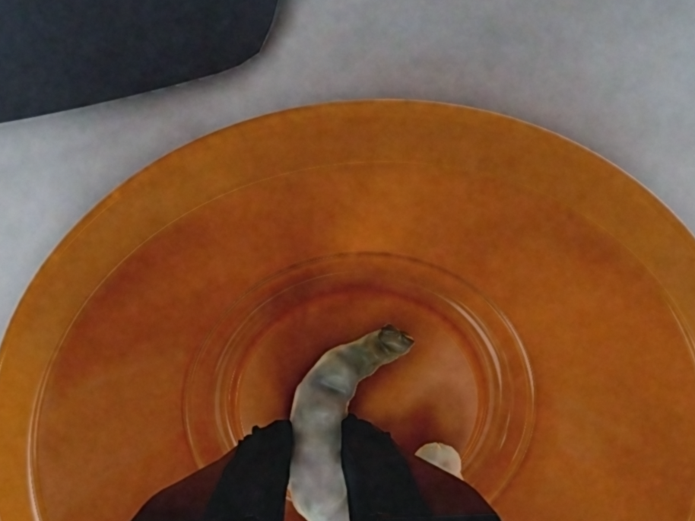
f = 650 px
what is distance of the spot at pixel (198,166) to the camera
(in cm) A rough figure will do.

12 cm

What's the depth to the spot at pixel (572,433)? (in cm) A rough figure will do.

17 cm

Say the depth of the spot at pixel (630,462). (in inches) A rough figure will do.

6 in

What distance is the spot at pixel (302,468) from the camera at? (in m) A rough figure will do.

0.16 m

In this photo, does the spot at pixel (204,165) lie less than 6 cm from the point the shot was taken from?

no

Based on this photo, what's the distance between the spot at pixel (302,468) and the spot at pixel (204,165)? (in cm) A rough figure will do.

9 cm

